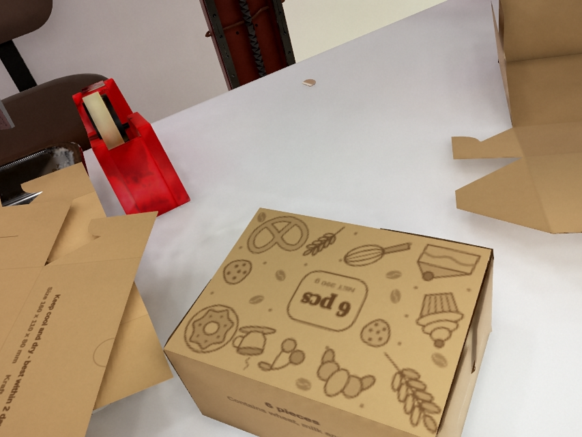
front-most of the closed brown printed box seen at (323, 358), the spot at (577, 160): the closed brown printed box seen at (323, 358)
the tape roll seen at (108, 116) distance to camera: 52 centimeters
depth to the spot at (515, 133): 53 centimeters
the spot at (18, 402) z distance from camera: 33 centimeters
the tape roll seen at (108, 116) to the closed brown printed box seen at (323, 358) dist: 33 centimeters
camera-nearest of the spot at (314, 379) and the spot at (9, 32): the spot at (314, 379)
